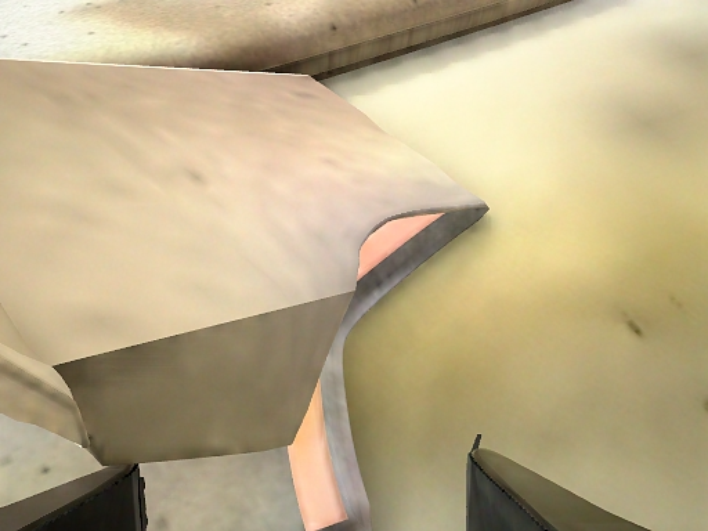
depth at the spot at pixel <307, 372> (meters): 0.125
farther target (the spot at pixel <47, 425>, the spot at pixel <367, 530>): spot at pixel <367, 530>
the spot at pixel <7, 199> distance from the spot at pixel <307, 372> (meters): 0.066
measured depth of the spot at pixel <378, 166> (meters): 0.192
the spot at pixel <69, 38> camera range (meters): 0.220
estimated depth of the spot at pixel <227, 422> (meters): 0.104
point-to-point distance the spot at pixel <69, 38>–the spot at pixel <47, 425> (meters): 0.189
